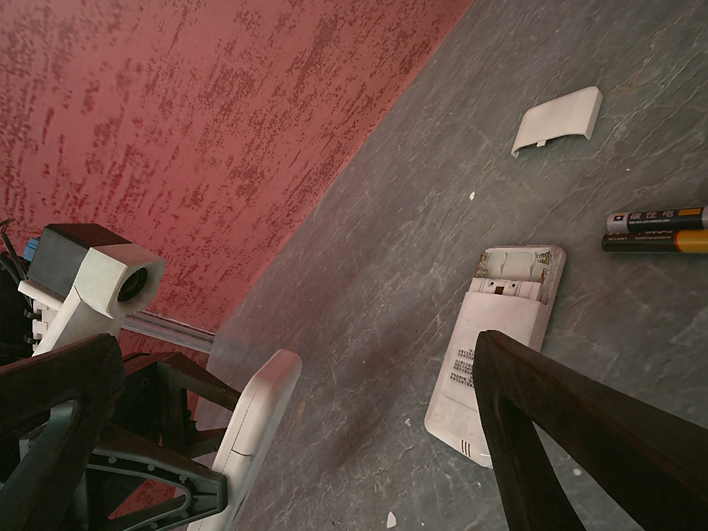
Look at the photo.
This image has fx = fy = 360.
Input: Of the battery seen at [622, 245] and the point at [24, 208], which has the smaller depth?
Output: the battery seen at [622, 245]
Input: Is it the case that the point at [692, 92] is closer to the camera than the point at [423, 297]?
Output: yes
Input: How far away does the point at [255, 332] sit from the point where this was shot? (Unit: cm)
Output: approx. 60.2 cm
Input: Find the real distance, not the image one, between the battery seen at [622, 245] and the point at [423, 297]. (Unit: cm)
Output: approx. 14.6 cm
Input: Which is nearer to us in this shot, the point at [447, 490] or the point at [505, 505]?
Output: the point at [505, 505]
